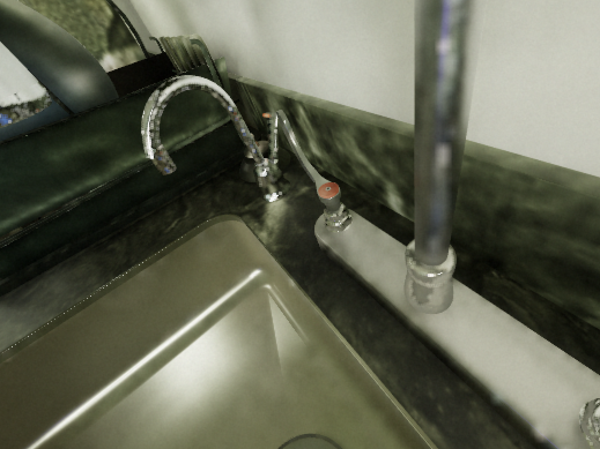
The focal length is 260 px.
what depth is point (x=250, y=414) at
Approx. 33.7 centimetres
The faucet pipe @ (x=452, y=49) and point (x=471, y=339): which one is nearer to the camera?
The faucet pipe @ (x=452, y=49)
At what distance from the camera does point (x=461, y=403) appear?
Approx. 15.4 centimetres
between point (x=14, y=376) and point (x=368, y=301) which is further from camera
Point (x=14, y=376)
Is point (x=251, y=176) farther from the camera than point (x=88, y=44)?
No
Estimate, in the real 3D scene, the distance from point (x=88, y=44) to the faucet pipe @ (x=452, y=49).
Approx. 102.0 centimetres
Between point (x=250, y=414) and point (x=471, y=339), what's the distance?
Approx. 28.2 centimetres
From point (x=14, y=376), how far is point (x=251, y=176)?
Approx. 32.3 centimetres
